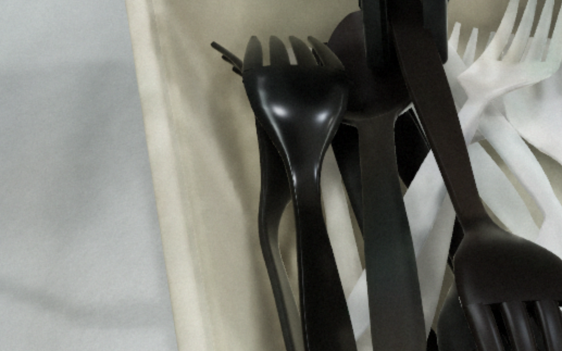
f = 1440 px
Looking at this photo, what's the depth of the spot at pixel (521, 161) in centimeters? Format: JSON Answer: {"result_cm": 36.5}
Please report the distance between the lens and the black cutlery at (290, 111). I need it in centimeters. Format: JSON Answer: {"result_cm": 37.2}
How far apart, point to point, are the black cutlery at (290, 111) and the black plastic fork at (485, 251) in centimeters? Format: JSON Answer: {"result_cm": 7.9}
